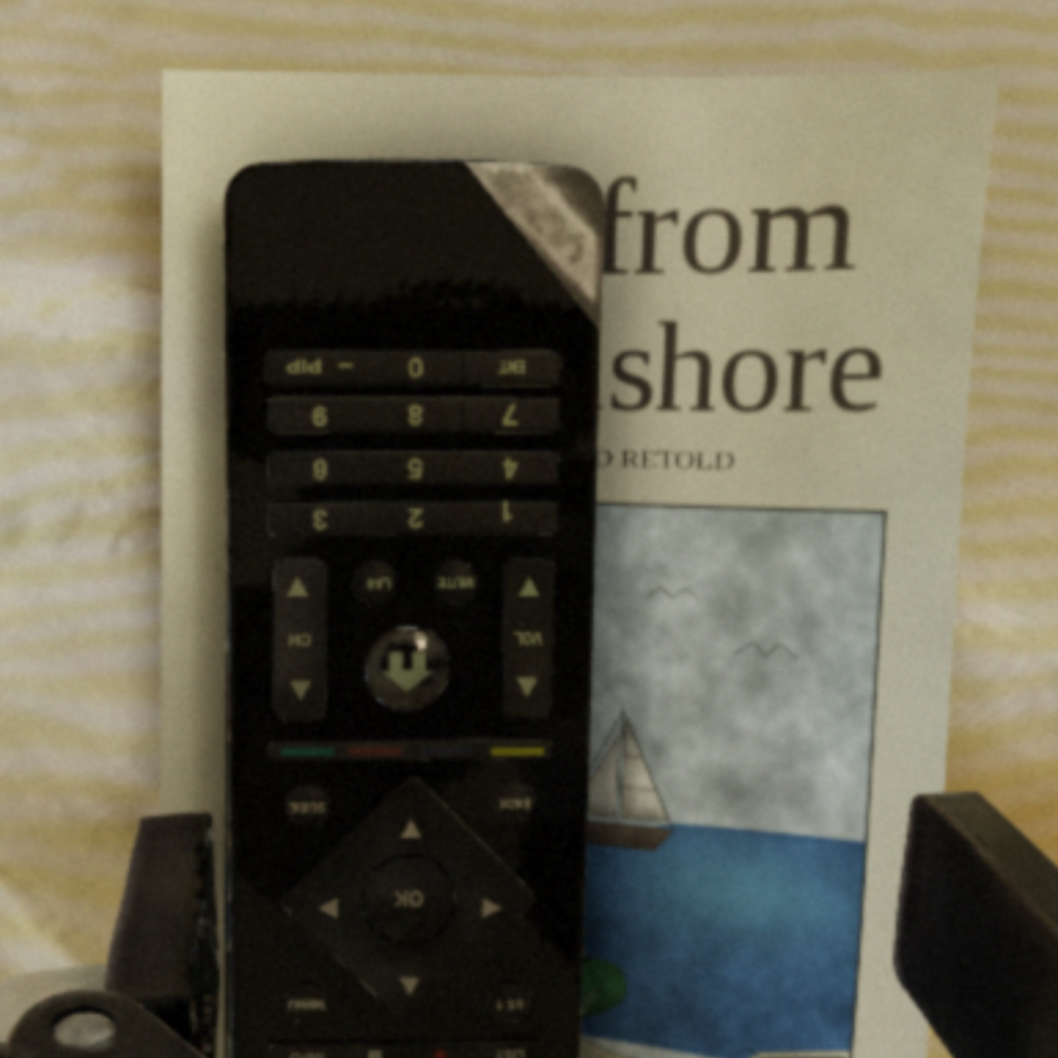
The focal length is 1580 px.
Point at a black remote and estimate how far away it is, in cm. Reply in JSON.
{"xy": [380, 556], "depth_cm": 23.2}
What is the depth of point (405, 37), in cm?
31.5
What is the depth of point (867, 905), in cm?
23.5
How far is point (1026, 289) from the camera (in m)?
0.321
